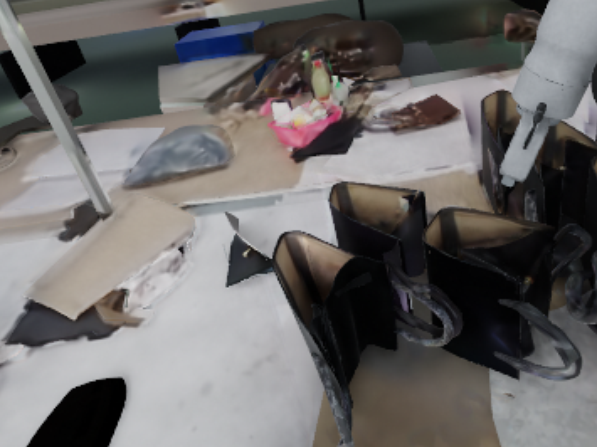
Query: What's the camera-distance offset of the spot at pixel column 150, row 217 beyond the black flap panel @ column 69, row 424?
(A) 2736 millimetres
(B) 1244 millimetres
(C) 566 millimetres
Result: C
Query: i need the depth for the spot at pixel column 98, row 205
(A) 813 millimetres
(B) 1488 millimetres
(C) 444 millimetres
Result: B
Query: In three-dimensional space, how far apart are the brown cardboard sheet @ column 421, row 429 and the black tote bag @ column 323, row 279?
(A) 296 millimetres
(B) 183 millimetres
Result: A
Query: Which one is closer up, the black tote bag @ column 323, row 279 or the brown cardboard sheet @ column 421, row 429?
(A) the black tote bag
(B) the brown cardboard sheet
Result: B
Query: I need to know which of the spot at pixel column 562, row 251 and the spot at pixel column 507, row 266 is farther from the camera.
(A) the spot at pixel column 507, row 266
(B) the spot at pixel column 562, row 251
Result: B
